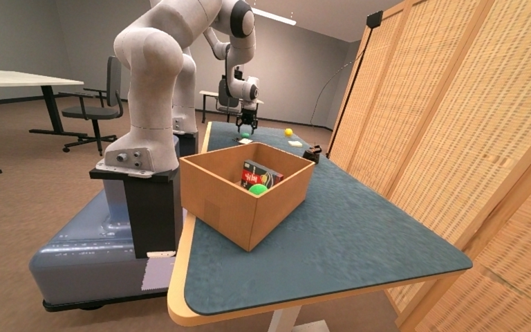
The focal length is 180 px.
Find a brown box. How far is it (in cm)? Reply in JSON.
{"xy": [217, 190], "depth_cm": 37.0}
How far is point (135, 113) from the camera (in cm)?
49.8
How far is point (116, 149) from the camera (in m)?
0.522
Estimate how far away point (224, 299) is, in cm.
28.6
